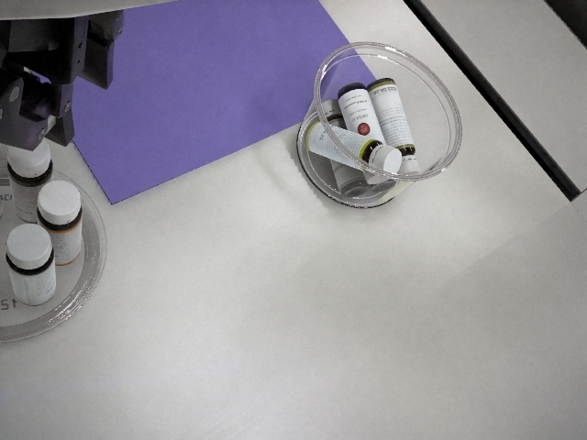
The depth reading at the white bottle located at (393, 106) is 47.5 cm.
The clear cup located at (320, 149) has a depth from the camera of 44.9 cm.
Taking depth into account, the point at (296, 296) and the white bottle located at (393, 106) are 16.3 cm apart.
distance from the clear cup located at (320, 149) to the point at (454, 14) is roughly 27.2 cm
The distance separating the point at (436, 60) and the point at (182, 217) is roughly 29.8 cm.
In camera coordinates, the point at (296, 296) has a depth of 44.2 cm.
